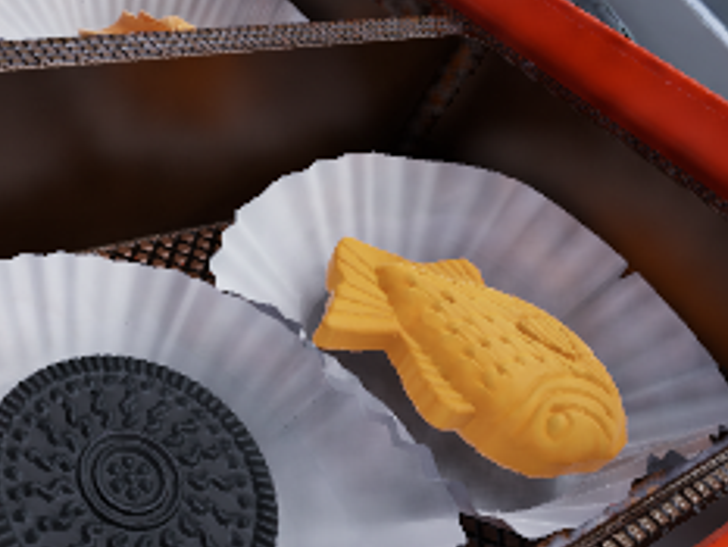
Which has the lower depth value, the point at <176, 351> or the point at <663, 70>? -> point at <176, 351>
Which has the lower depth value, the point at <110, 73> or the point at <642, 54>? -> point at <110, 73>
Which has the lower depth value, the point at <451, 107> or the point at <382, 345>? -> point at <382, 345>
How far does the point at <339, 101> lie from the point of view of this shot, in cm? Round it. Just the number. -> 18
